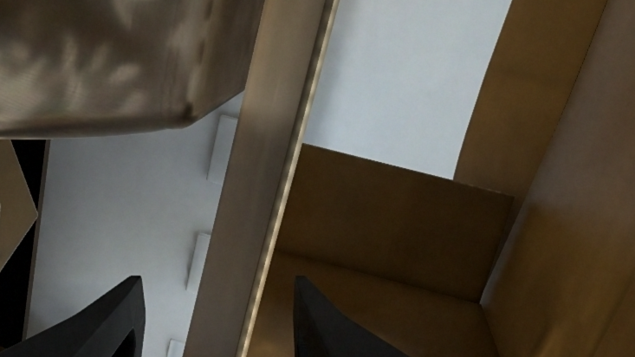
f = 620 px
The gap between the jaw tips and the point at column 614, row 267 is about 0.25 m.
